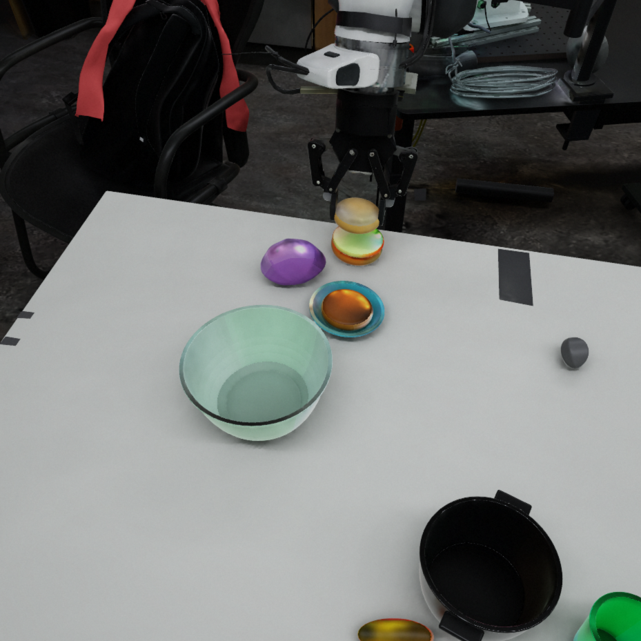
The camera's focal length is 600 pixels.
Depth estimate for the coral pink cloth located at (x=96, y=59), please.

The coral pink cloth located at (x=96, y=59) sits about 141.5 centimetres away.

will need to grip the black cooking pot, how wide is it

Approximately 12.3 centimetres.

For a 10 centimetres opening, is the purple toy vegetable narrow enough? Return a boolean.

true

